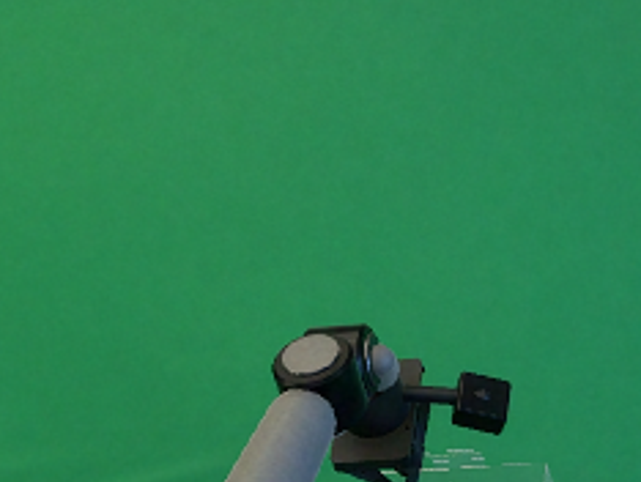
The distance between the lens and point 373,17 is 412 cm.
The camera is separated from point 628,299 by 382 cm.
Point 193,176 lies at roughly 405 cm from the camera.
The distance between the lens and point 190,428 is 385 cm.
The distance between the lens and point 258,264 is 396 cm.
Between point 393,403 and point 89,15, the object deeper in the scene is point 89,15.
